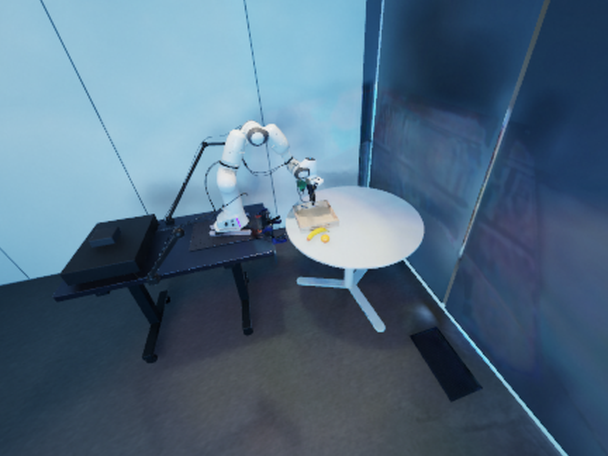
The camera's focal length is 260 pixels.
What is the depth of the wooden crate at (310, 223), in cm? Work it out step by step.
Physical size ≈ 29.2 cm
Opposite edges: (295, 220), (334, 212)
Size in pixels = √((334 - 295)² + (220 - 212)²) = 40 px
Distance from the camera = focal length · physical size / size in pixels = 260 · 29.2 / 40 = 189.8 cm
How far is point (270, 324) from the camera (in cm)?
206.4
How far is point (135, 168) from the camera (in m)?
2.297
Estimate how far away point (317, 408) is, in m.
1.585
